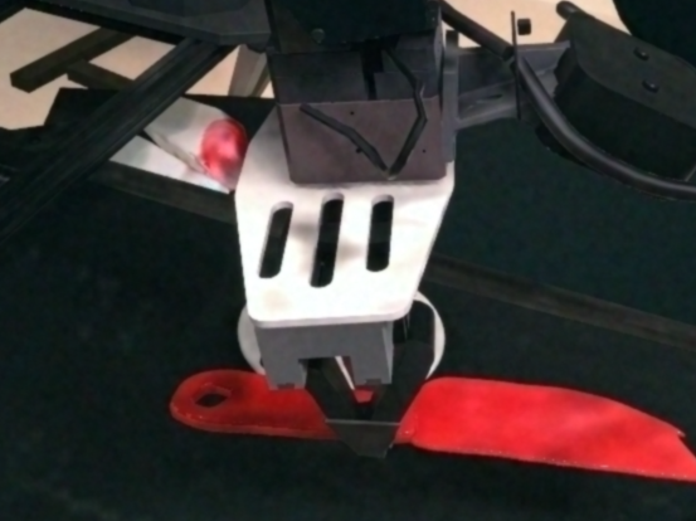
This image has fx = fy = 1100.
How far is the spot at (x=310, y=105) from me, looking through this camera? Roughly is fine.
Roughly 31cm.
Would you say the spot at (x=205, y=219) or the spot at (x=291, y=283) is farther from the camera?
The spot at (x=205, y=219) is further away.
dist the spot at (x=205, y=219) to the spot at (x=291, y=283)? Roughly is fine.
About 33cm, straight-line.
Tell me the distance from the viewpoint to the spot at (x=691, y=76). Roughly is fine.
Estimated at 33cm.
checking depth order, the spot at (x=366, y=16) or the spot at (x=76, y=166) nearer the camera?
Should be the spot at (x=366, y=16).
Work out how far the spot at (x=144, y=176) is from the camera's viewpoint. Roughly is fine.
Roughly 65cm.
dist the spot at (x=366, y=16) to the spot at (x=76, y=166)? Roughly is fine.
Just about 38cm.
